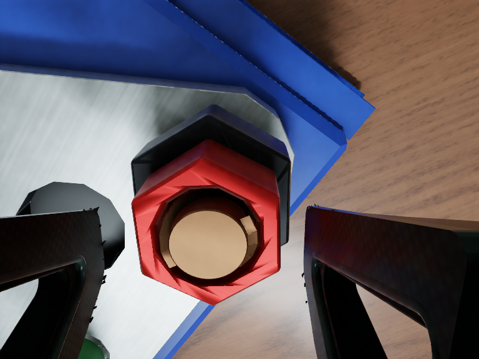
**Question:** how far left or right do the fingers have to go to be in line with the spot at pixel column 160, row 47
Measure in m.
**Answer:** left 0.016

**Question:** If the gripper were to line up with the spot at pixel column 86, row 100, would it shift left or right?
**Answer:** left

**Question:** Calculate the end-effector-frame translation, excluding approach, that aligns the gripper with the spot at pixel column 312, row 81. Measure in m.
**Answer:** right 0.032 / up 0.029

